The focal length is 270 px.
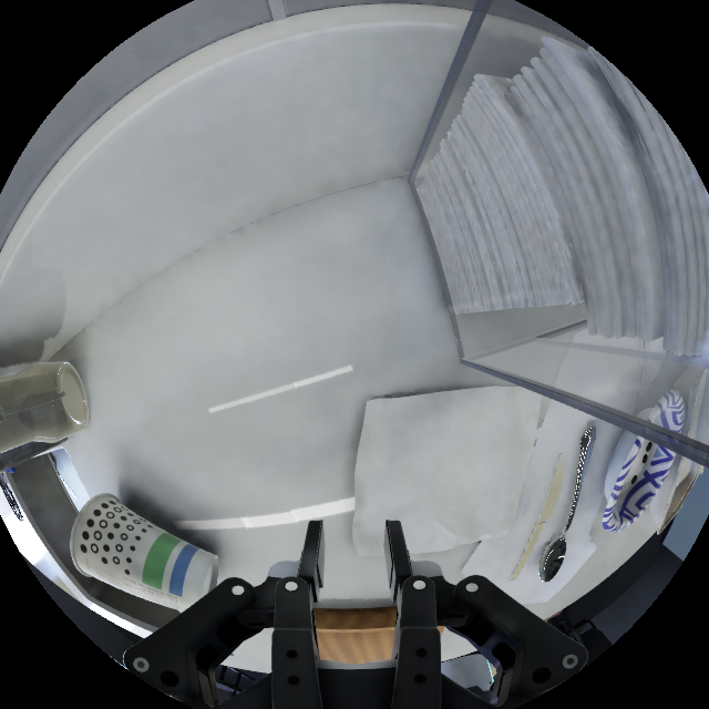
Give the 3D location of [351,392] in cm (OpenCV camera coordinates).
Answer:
(-0.2, 2.1, 14.7)

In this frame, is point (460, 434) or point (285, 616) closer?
point (285, 616)

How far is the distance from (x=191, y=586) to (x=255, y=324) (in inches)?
7.58

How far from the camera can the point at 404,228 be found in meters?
0.14

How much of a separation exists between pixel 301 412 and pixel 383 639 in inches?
11.23

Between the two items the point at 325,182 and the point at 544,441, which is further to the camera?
the point at 544,441

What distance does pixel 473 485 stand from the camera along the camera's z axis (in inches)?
6.02

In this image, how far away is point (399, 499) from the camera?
0.15 m

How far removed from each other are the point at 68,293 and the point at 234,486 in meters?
0.17

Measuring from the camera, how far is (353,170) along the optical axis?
0.11m

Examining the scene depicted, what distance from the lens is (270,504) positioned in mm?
156

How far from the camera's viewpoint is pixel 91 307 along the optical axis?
0.12 metres

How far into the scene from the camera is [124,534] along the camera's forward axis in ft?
0.38

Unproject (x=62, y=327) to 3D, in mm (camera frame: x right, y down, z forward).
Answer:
(-222, -21, 115)

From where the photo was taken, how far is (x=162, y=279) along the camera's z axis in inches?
5.47

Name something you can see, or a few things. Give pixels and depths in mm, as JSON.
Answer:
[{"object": "blue patterned paper plate", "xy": [628, 466], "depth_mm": 116}, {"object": "napkin", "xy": [427, 462], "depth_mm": 151}, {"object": "paper cup", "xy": [136, 562], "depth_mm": 104}, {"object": "wooden tray wall", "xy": [359, 625], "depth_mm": 150}, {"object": "plastic knife", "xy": [558, 470], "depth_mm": 151}]

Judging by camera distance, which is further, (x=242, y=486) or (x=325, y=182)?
(x=242, y=486)

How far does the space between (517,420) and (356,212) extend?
6.34 inches
